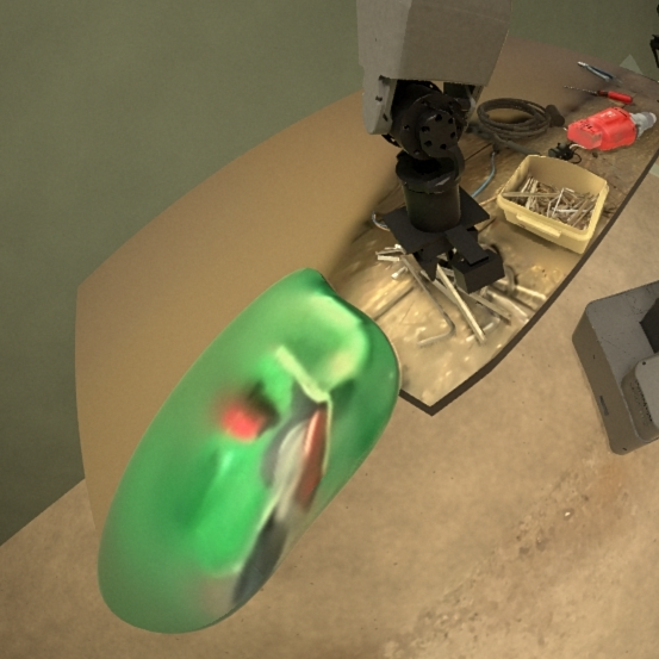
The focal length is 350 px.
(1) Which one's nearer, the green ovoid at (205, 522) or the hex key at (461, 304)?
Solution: green ovoid
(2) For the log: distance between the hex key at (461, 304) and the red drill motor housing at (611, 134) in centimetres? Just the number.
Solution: 51.3
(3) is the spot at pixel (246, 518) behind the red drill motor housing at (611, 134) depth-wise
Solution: No.
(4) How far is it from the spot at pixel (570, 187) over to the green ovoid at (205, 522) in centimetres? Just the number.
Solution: 70.4
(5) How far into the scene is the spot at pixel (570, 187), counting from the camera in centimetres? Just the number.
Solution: 45.5
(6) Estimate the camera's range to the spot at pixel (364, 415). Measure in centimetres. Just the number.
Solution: 35.6
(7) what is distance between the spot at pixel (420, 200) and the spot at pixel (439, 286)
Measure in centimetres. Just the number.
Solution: 17.0
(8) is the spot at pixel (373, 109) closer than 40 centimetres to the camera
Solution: Yes.
